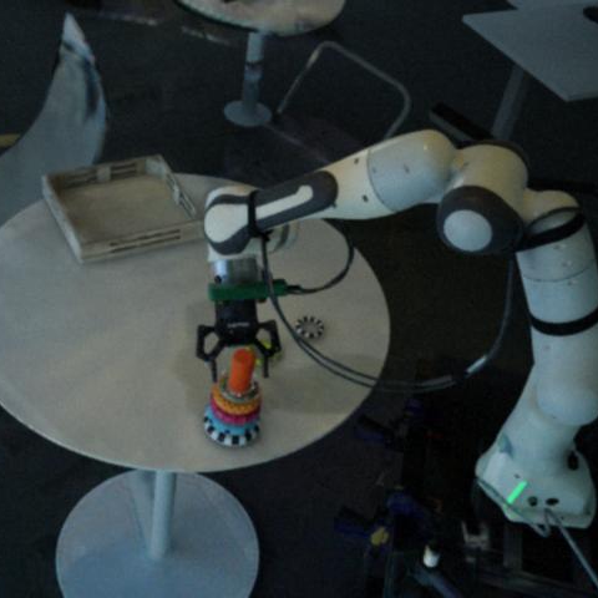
1. Determine the physical width of the wooden tray box.
0.31 m
2. Which is closer: the wooden tray box, the clear ring located at [226, 373]?
the clear ring
3. Please give distance of the magenta ring located at [247, 417] from the wooden tray box located at [140, 206].
0.74 m
